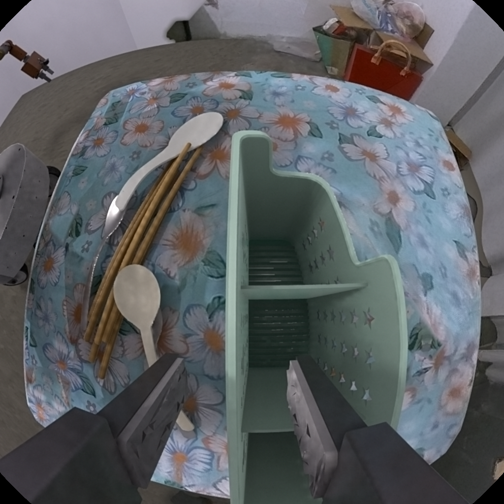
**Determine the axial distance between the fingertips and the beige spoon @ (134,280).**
About 14.1 cm along the axis.

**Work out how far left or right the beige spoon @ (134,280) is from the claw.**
Roughly 10.9 cm left for the beige spoon @ (134,280).

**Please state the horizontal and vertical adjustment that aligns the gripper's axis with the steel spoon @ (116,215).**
Go 15.6 cm left and 8.6 cm up.

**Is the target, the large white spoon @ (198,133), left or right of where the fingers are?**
That's left.

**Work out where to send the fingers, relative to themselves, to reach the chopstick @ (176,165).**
Looks like 7.8 cm left, 13.8 cm up and 16.5 cm forward.

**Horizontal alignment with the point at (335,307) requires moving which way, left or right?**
Right for the point at (335,307).

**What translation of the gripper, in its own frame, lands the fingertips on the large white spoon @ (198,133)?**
The fingertips will meet the large white spoon @ (198,133) after a gripper-frame move of 6.2 cm left, 19.1 cm up and 19.0 cm forward.

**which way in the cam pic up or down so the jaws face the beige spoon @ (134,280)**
Direction: up.

